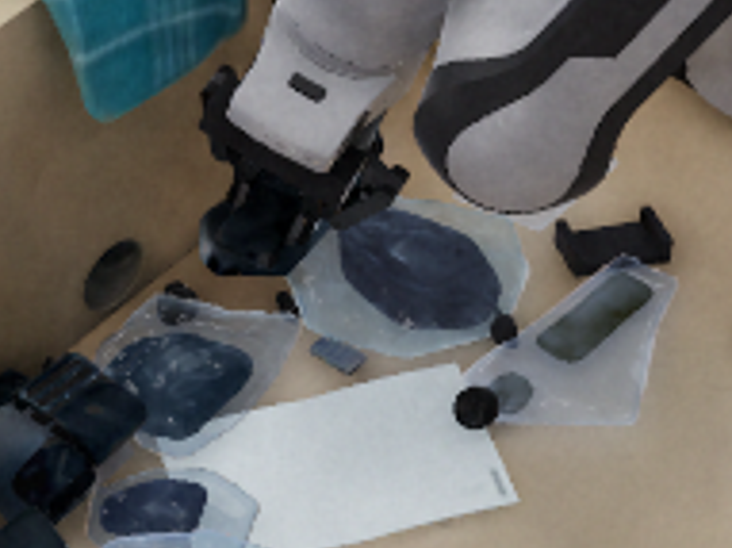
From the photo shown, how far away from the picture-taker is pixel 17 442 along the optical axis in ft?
4.32

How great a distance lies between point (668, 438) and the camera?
1.36 m

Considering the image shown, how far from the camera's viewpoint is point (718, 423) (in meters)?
1.37

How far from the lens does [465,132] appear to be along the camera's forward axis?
108.9 centimetres

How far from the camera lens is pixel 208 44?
50.92 inches

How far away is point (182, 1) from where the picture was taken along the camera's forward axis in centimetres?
125.9

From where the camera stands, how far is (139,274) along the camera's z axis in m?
1.43

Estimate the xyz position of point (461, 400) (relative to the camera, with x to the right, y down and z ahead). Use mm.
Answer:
(58, 77, 1346)

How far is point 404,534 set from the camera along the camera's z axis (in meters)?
1.32

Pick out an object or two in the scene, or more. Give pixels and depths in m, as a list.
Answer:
- black strap [55, 450]: 1.301 m
- large clear bag [216, 365]: 1.362 m
- white paper sheet [327, 480]: 1.339 m

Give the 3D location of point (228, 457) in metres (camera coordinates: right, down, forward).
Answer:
(-0.085, 0.113, 1.349)
